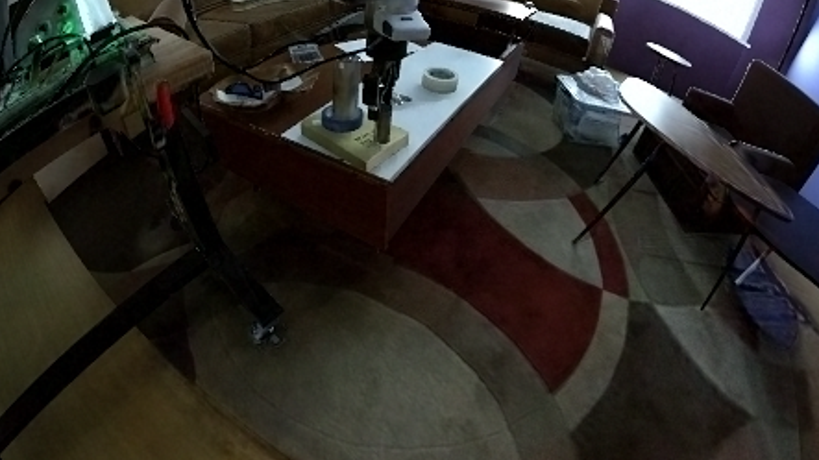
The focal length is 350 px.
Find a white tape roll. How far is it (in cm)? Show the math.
Pixel: (442, 84)
Opposite edges: (421, 80), (458, 80)
Size in pixels = 458 - 421 = 37 px
Physical size ≈ 10.5 cm
Distance = focal length * physical size / size in pixels = 350 * 10.5 / 37 = 99.3 cm
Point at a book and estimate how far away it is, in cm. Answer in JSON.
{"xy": [366, 159], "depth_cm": 66.6}
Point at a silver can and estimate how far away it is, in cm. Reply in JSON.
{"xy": [346, 71], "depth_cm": 63.4}
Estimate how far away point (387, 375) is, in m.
0.77
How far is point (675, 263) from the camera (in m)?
1.18
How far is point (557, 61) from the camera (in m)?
1.87
